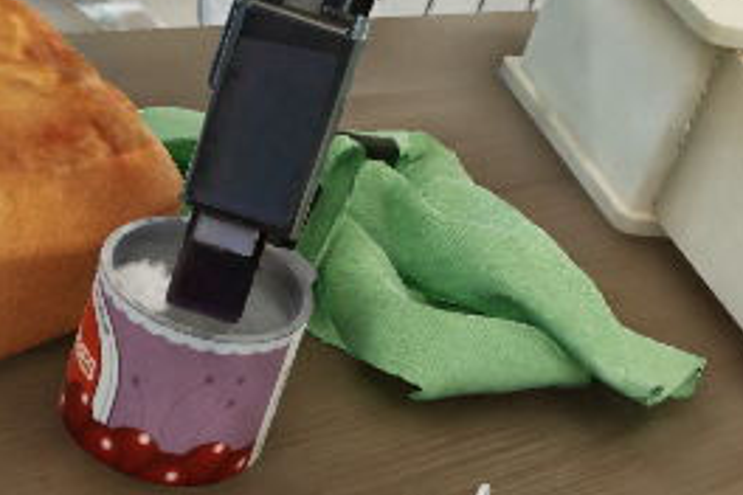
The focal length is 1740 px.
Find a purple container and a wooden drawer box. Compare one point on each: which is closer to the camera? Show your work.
Purple container: at (159, 383), depth ≈ 50.5 cm
Wooden drawer box: at (631, 66), depth ≈ 79.3 cm
Depths: 50.5 < 79.3
Closer to the camera: purple container
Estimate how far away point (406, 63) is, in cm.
85.9
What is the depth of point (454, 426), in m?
0.603
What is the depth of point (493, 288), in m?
0.641
